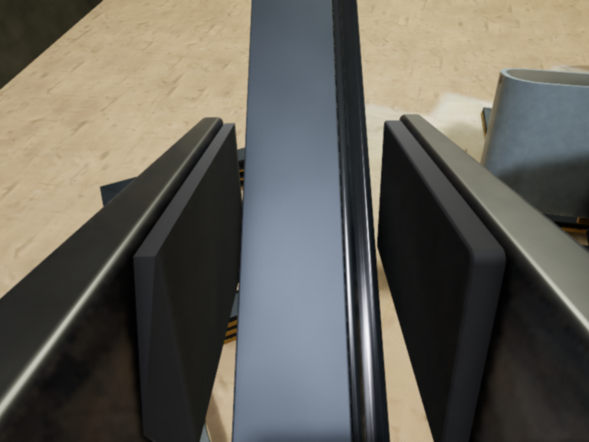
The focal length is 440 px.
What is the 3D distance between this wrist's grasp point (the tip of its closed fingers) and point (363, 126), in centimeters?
2.3

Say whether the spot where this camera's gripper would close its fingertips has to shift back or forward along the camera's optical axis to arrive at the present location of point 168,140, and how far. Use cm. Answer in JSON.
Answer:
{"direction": "forward", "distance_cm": 49.8}

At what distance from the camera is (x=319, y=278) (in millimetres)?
85

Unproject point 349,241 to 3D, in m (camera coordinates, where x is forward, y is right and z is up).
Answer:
(0.088, 0.011, -0.004)

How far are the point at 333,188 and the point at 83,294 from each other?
0.064 meters

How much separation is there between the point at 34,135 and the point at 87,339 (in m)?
0.677

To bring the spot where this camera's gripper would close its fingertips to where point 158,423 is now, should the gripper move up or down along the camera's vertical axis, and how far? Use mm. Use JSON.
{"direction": "down", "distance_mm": 27}

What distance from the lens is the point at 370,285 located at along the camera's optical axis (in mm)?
90

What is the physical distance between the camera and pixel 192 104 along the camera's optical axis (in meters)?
0.649

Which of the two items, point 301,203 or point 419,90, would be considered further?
point 419,90

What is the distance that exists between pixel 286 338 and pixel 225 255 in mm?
20

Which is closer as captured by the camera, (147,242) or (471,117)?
(147,242)

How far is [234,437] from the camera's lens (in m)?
0.075

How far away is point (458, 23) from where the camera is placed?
811mm

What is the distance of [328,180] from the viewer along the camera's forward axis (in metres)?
0.093

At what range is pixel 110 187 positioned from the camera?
47.3 centimetres

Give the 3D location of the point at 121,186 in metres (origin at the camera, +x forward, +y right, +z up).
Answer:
(0.473, -0.181, 0.036)

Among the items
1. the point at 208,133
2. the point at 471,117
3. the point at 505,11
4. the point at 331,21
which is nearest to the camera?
the point at 208,133

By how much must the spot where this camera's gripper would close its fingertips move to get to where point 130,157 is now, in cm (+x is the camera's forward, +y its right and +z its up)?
(47.7, -21.0, 7.3)

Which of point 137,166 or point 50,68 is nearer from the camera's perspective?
point 137,166

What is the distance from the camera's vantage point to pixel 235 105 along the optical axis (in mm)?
644

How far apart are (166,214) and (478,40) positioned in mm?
849

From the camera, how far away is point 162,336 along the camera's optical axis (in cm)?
4.4

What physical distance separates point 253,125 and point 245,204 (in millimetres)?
19

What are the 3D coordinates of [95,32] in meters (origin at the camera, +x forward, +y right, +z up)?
(0.827, -0.363, 0.344)

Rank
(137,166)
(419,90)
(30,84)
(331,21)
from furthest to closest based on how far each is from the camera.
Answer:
(30,84) → (419,90) → (137,166) → (331,21)

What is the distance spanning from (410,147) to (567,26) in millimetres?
933
